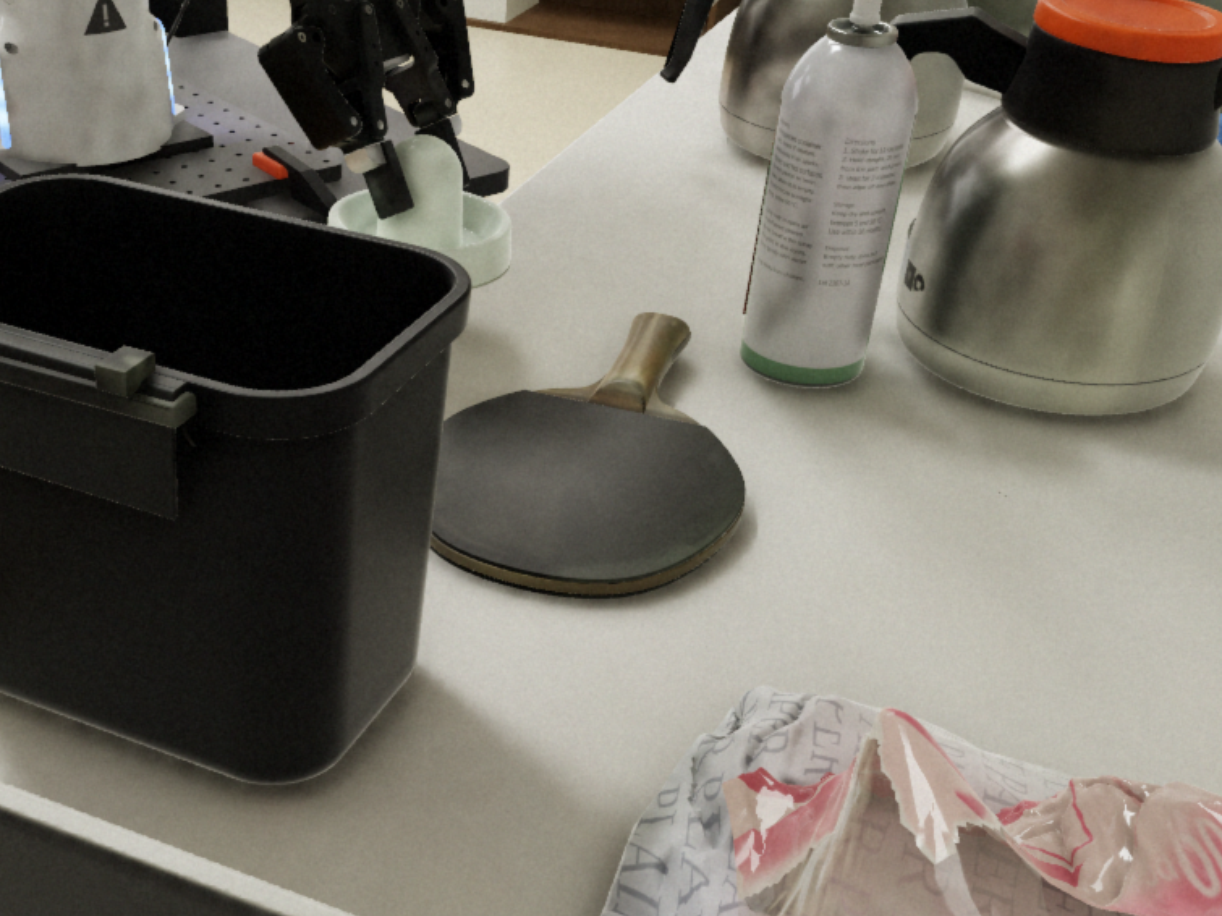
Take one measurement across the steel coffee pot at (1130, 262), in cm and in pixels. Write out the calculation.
Real span ~ 17.2 cm
Edges: (1033, 409), (1094, 50)
Apparent span = sqrt((1094 - 1033)**2 + (409 - 50)**2) = 364 px
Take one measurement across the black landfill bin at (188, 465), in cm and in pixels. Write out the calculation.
Real span ~ 19.7 cm
Edges: (77, 720), (193, 195)
Apparent span = sqrt((193 - 77)**2 + (720 - 195)**2) = 538 px
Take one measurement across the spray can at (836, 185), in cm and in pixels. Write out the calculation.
Real span ~ 6.5 cm
Edges: (767, 171), (897, 199)
Apparent span = sqrt((897 - 767)**2 + (199 - 171)**2) = 133 px
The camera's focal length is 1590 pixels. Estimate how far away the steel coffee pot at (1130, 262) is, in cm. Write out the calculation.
Distance from the camera = focal length * real span / apparent span = 1590 * 17.2 / 364 = 75.1 cm
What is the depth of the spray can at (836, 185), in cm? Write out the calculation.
Distance from the camera = focal length * real span / apparent span = 1590 * 6.5 / 133 = 77.7 cm
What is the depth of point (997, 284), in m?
0.79
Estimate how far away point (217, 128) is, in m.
1.33
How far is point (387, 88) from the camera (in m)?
0.86
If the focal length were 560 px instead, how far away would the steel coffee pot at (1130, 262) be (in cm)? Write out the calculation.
Distance from the camera = focal length * real span / apparent span = 560 * 17.2 / 364 = 26.5 cm
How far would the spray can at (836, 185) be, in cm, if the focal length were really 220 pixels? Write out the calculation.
Distance from the camera = focal length * real span / apparent span = 220 * 6.5 / 133 = 10.8 cm
